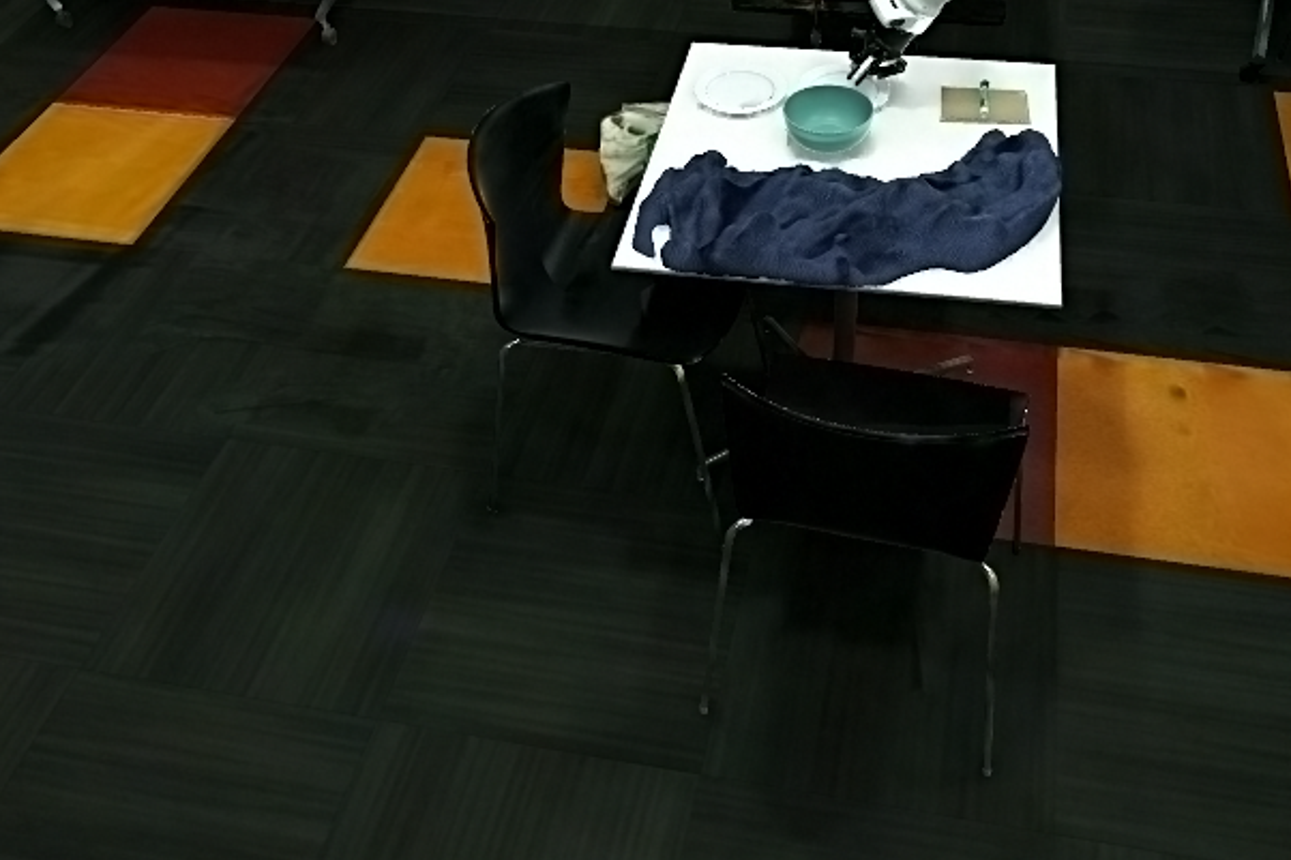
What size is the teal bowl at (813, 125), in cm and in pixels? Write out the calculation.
True span ≈ 16.5 cm
Opposite edges: (785, 117), (872, 117)
Span in pixels = 872 − 785 = 87 px
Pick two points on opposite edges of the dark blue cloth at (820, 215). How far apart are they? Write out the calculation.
True span ≈ 73.2 cm
Opposite edges: (634, 230), (1057, 198)
Span in pixels = √((1057 − 634)² + (230 − 198)²) = 424 px
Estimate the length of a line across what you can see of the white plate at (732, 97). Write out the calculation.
True span ≈ 18.9 cm
Opposite edges: (692, 87), (786, 87)
Span in pixels = 786 − 692 = 94 px
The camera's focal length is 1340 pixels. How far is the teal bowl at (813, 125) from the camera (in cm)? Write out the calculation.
Depth = focal length × true span / span in pixels = 1340 × 16.5 / 87 = 254.1 cm
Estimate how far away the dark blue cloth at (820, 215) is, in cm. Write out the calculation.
Depth = focal length × true span / span in pixels = 1340 × 73.2 / 424 = 231.3 cm
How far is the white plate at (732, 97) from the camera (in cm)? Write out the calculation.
Depth = focal length × true span / span in pixels = 1340 × 18.9 / 94 = 269.4 cm
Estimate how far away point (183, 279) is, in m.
3.458
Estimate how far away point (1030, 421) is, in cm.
298.6
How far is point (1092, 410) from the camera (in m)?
3.004
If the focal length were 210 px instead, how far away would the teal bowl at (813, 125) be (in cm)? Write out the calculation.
Depth = focal length × true span / span in pixels = 210 × 16.5 / 87 = 39.8 cm
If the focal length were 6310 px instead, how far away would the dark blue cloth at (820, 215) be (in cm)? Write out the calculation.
Depth = focal length × true span / span in pixels = 6310 × 73.2 / 424 = 1089.4 cm
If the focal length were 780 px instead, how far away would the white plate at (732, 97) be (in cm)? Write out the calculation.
Depth = focal length × true span / span in pixels = 780 × 18.9 / 94 = 156.8 cm
